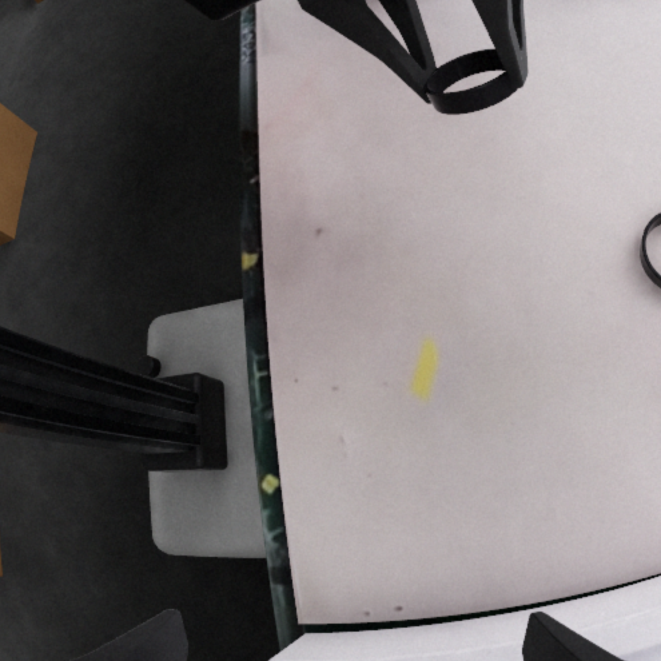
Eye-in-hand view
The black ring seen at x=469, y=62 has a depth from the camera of 215mm.
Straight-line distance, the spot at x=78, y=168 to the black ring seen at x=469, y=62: 1659mm.
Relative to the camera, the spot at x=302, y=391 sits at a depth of 278mm.
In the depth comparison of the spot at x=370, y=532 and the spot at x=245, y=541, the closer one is the spot at x=370, y=532.
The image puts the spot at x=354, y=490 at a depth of 255mm.
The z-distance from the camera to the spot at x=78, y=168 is 1546mm.
